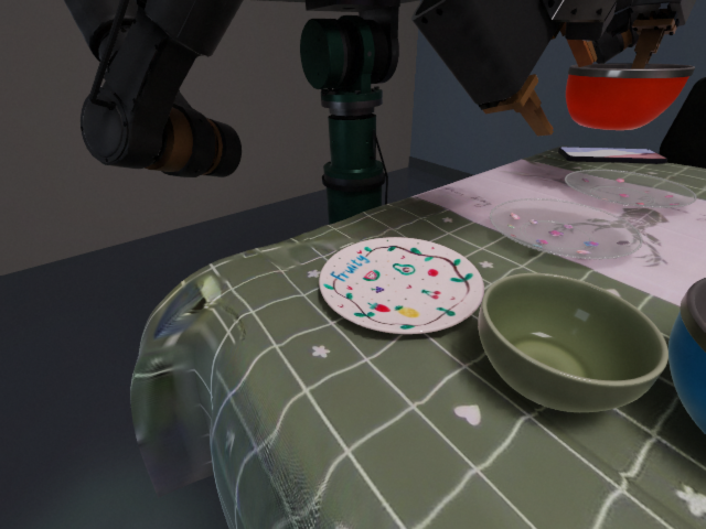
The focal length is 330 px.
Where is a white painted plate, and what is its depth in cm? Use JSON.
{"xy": [408, 272], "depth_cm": 31.5}
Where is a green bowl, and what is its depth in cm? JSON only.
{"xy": [565, 370], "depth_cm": 21.4}
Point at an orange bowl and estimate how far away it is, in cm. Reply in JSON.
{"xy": [609, 99], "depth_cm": 38.5}
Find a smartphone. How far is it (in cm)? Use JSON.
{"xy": [609, 158], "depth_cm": 59.1}
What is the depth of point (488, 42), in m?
0.229
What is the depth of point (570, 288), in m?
0.226
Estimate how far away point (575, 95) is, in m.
0.415
